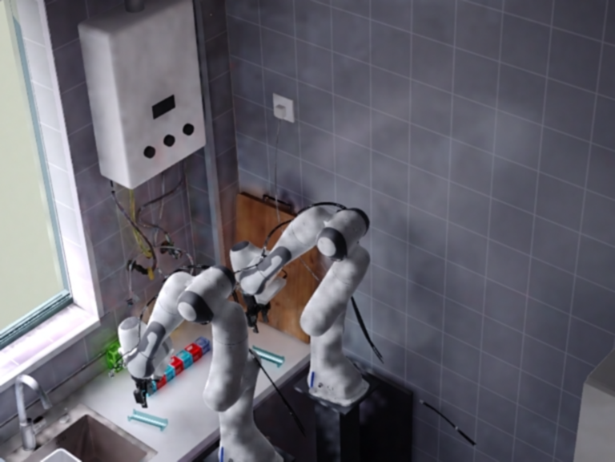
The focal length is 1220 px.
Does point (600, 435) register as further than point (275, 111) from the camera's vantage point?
No

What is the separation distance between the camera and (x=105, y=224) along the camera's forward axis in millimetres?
4202

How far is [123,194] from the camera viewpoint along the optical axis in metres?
4.219

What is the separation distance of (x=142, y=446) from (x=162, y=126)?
1.079 metres

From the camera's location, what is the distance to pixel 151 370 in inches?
154.42

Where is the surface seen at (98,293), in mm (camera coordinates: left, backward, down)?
(734, -4303, 221)

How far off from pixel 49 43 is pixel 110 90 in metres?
0.235

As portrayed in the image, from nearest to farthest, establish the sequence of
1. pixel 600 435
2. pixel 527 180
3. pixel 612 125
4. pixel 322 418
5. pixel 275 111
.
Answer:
pixel 600 435 → pixel 612 125 → pixel 527 180 → pixel 275 111 → pixel 322 418

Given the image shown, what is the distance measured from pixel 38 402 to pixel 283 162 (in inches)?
46.74

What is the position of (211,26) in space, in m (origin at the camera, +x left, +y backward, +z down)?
(0.320, -4.053, -0.678)

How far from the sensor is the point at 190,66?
4012 mm

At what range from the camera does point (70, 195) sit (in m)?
4.073

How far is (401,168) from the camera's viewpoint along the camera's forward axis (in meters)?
3.886

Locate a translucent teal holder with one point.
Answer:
[154, 419]

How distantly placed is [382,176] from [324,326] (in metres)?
0.535

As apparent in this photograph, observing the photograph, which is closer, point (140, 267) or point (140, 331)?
point (140, 331)

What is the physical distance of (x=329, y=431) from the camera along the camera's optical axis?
4.401 metres

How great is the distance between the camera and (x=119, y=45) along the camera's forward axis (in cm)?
372.7

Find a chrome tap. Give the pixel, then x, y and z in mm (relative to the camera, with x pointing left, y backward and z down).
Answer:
[28,438], at (936, -4100, 694)
